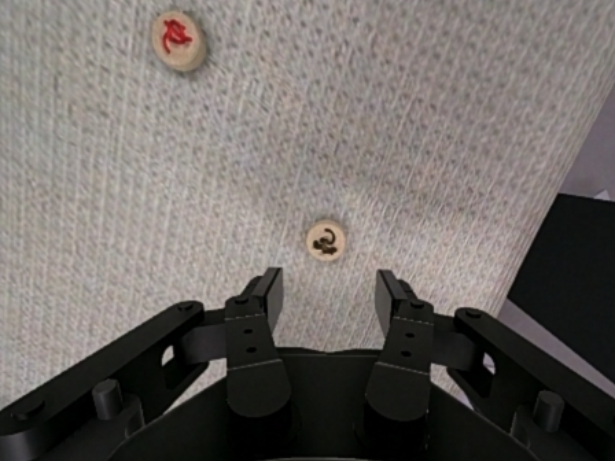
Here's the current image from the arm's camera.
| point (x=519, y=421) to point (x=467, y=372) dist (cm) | 4 |
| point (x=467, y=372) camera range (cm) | 10 |
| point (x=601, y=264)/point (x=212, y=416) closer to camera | point (x=212, y=416) |
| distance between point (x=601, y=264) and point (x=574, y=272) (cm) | 3 |
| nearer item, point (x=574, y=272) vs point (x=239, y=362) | point (x=239, y=362) |
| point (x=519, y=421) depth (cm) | 7 |
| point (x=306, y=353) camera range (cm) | 9 |
